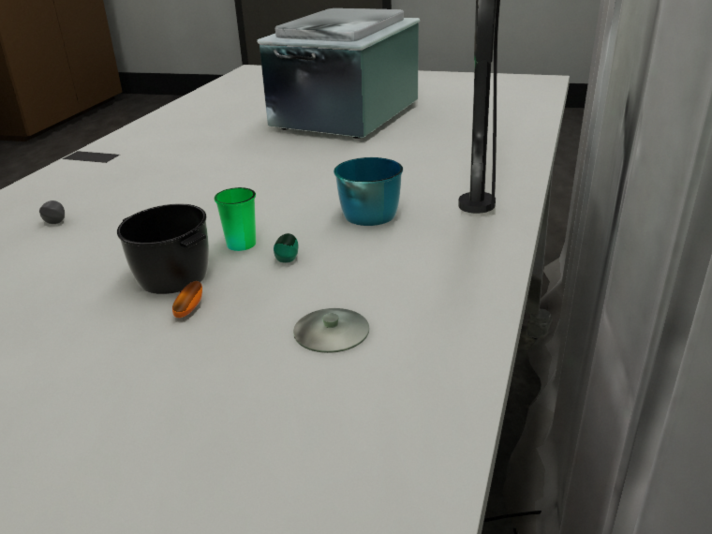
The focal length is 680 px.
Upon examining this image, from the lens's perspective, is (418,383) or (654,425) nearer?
(654,425)

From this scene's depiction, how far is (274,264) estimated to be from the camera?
3.187 ft

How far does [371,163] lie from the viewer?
3.652 ft

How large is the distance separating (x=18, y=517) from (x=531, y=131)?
1.188 m

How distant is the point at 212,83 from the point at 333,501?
1563 millimetres

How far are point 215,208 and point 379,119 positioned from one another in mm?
478

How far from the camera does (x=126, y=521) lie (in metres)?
0.581

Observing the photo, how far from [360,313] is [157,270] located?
269mm

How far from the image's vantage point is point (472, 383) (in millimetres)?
721

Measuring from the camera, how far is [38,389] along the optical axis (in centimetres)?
74.5

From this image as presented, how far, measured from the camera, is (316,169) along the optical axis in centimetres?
129.8

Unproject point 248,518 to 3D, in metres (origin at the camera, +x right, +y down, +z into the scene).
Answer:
(-0.091, 0.213, 0.578)

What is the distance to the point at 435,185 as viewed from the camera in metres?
1.204

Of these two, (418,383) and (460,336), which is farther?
(460,336)

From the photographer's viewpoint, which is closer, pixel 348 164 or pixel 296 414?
pixel 296 414

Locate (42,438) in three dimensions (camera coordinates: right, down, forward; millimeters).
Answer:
(-310, 170, 675)

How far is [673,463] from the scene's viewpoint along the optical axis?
0.493 m
